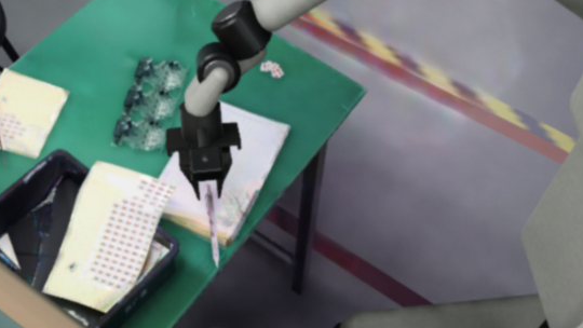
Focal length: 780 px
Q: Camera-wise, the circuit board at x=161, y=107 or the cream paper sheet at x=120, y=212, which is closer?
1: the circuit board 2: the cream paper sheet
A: 2
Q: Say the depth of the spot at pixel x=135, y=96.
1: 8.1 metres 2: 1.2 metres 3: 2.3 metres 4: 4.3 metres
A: 2
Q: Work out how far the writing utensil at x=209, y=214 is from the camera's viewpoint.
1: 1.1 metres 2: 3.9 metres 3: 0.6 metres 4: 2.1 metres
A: 1
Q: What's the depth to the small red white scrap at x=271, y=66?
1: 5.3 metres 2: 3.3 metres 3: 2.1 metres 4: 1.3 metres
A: 4
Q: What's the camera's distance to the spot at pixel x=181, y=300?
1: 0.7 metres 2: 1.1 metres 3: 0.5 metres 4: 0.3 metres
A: 2
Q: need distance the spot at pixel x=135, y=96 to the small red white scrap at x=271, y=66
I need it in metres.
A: 0.2 metres
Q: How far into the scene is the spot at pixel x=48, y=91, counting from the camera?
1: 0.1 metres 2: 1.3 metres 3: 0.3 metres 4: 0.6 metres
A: 2
